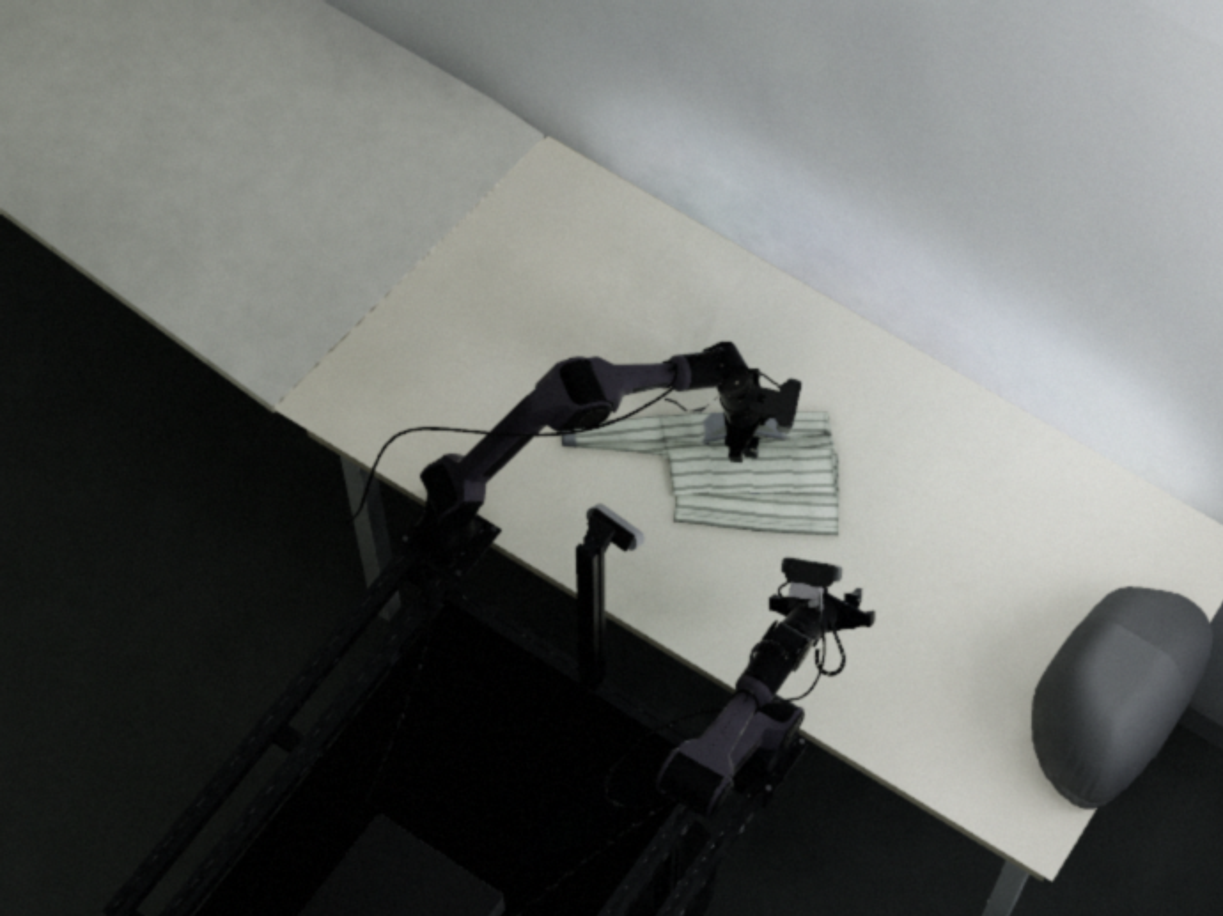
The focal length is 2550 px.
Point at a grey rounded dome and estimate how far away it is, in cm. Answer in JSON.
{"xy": [1106, 674], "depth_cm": 381.7}
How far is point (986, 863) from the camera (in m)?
4.752
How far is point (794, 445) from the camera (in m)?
4.220
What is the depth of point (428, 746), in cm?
394.8
